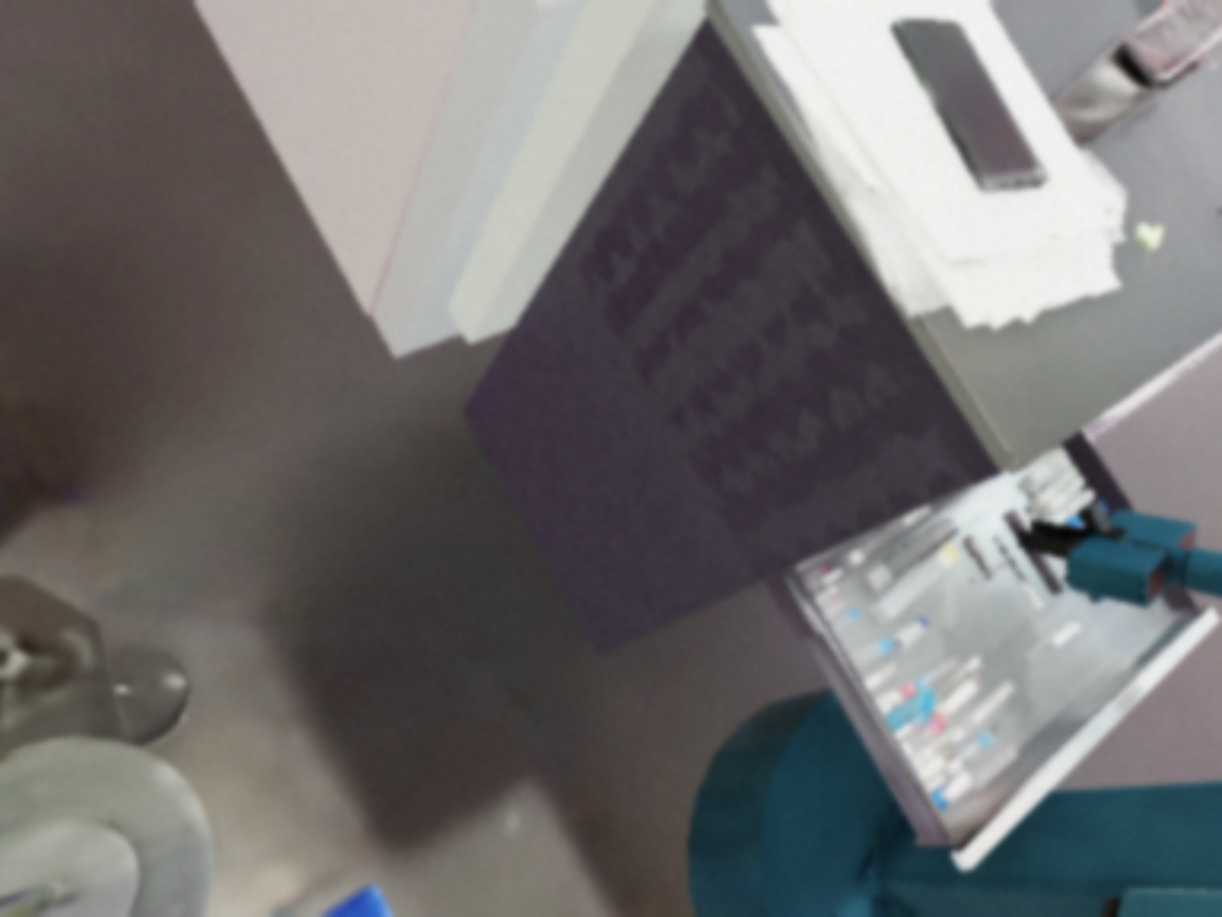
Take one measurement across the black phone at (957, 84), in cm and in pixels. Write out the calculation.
Physical size ≈ 17.5 cm
Edges: (920, 19), (1018, 190)
Size in pixels = √((1018 - 920)² + (190 - 19)²) = 197 px
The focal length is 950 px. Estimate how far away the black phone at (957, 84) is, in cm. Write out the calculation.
Depth = focal length × physical size / size in pixels = 950 × 17.5 / 197 = 84.4 cm
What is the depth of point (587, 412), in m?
1.224
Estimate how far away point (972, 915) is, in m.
1.252
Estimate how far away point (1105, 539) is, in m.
1.088
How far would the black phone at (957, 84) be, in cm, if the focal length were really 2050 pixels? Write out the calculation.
Depth = focal length × physical size / size in pixels = 2050 × 17.5 / 197 = 182.1 cm
